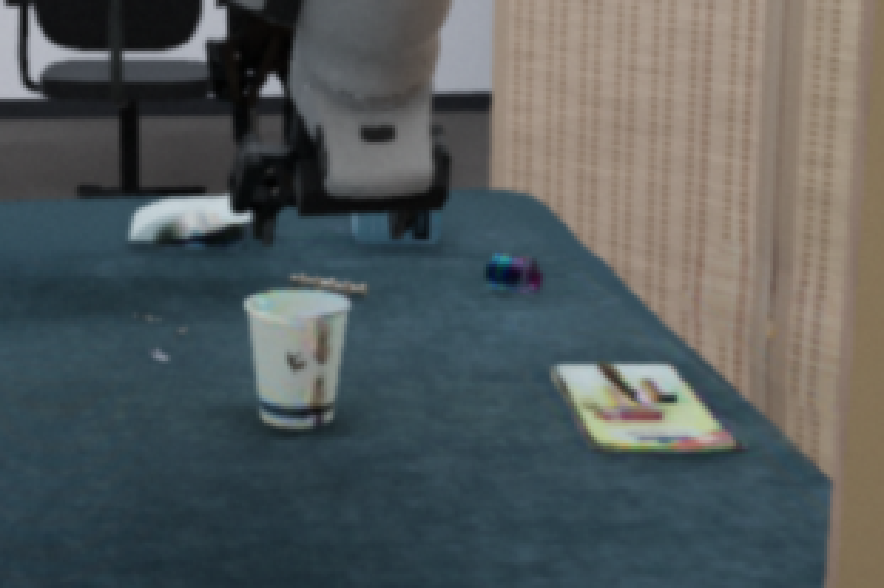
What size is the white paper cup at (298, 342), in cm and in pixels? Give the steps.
Physical span ~ 10.8 cm
Edge pixels: (298, 289), (298, 428)
Apparent span = 428 - 289 = 139 px
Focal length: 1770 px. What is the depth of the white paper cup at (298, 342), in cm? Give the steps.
Depth = focal length * physical span / apparent span = 1770 * 10.8 / 139 = 137.5 cm
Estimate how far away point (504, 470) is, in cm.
120.2
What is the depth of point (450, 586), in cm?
101.8
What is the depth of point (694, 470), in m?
1.205
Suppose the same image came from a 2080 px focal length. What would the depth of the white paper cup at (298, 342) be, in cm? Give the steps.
Depth = focal length * physical span / apparent span = 2080 * 10.8 / 139 = 161.6 cm
